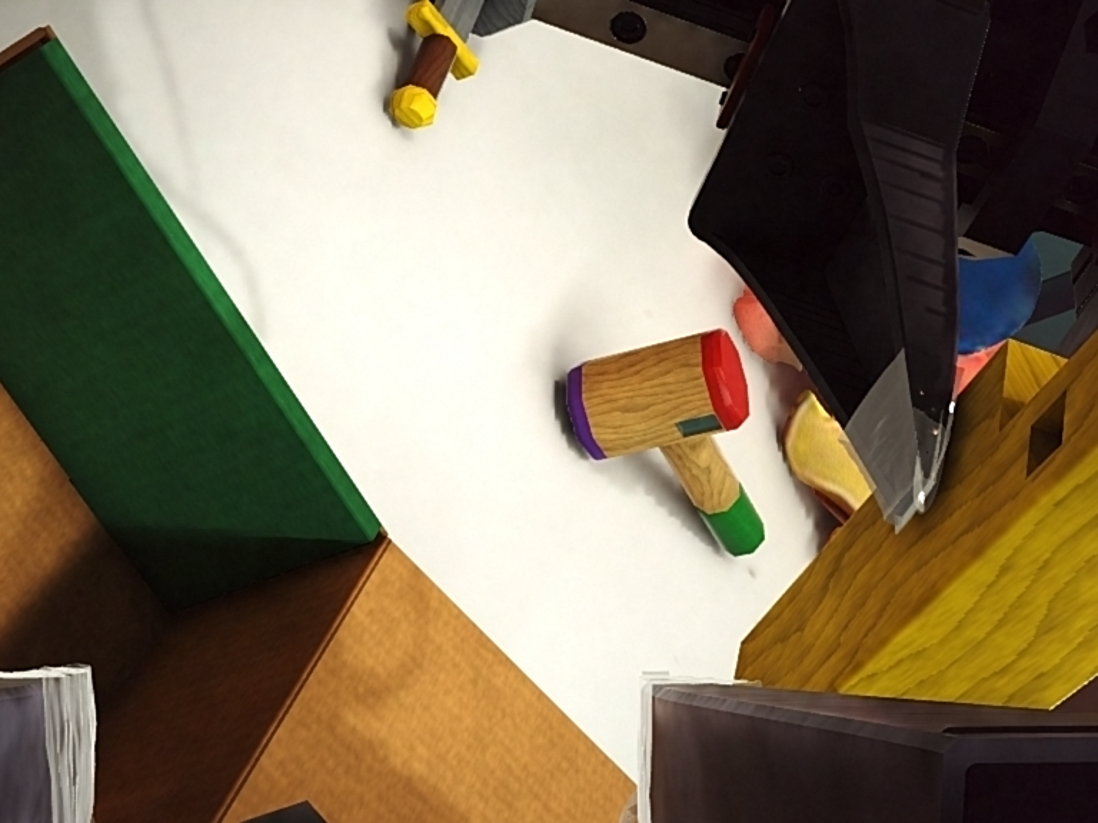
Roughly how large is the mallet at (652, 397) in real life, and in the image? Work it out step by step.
Actual size ≈ 7.8 cm
Edges: (570, 418), (744, 374)
Size in the image = √((744 − 570)² + (418 − 374)²) = 179 px
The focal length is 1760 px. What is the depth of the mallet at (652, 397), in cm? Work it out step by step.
Distance from the camera = focal length × actual size / size in the image = 1760 × 7.8 / 179 = 76.7 cm
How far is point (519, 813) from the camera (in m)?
0.461
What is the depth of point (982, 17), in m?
0.262
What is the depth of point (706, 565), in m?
0.842
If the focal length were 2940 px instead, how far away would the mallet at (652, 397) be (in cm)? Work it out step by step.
Distance from the camera = focal length × actual size / size in the image = 2940 × 7.8 / 179 = 128.1 cm
